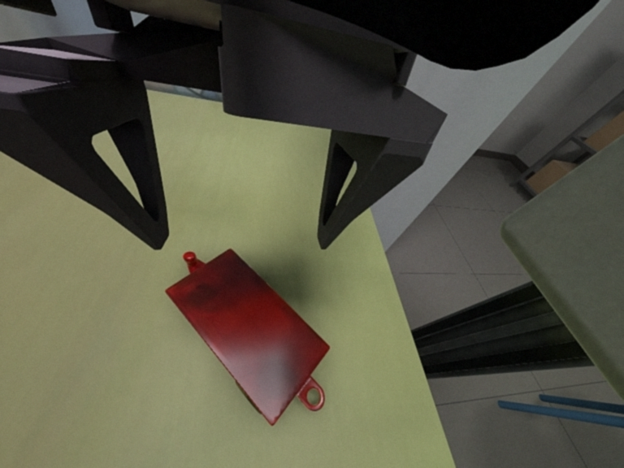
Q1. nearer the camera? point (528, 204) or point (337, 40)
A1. Point (337, 40).

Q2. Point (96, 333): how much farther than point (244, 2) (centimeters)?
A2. 16 cm.

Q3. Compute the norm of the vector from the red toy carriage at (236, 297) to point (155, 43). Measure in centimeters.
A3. 19 cm.

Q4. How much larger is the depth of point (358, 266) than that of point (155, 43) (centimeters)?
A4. 23 cm.

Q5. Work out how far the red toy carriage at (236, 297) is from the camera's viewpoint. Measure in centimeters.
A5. 21 cm.

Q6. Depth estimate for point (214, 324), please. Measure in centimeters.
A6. 19 cm.

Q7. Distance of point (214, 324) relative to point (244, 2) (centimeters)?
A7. 21 cm.

